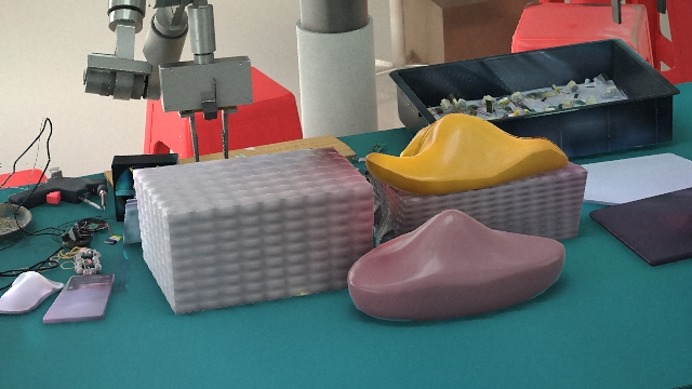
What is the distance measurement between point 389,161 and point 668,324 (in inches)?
22.88

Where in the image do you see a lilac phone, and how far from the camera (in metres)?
(91, 292), 4.401 metres

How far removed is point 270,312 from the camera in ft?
14.15

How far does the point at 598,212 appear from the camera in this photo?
4603 mm

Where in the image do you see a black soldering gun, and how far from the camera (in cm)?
[66, 192], 478.0 cm

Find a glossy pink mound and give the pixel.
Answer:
[476,273]

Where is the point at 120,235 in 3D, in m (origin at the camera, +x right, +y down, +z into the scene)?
(-0.406, 0.073, 4.645)

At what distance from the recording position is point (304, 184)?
4.34 metres

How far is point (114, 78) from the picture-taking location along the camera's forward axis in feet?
16.00

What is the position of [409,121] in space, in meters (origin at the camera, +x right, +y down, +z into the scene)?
(0.123, -0.142, 5.010)

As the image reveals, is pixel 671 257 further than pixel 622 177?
No

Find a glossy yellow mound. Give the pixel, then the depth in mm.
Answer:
(494, 156), 4459 mm

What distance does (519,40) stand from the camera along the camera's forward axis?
20.624ft

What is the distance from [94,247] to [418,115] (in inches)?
27.15

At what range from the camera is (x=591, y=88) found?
513.6cm

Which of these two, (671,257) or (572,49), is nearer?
(671,257)

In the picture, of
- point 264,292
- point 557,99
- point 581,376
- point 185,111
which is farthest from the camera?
point 557,99

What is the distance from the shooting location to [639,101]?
484.9 cm

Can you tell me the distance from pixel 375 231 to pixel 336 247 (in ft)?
0.71

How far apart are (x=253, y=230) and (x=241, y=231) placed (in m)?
0.02

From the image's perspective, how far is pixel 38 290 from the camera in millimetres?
4393
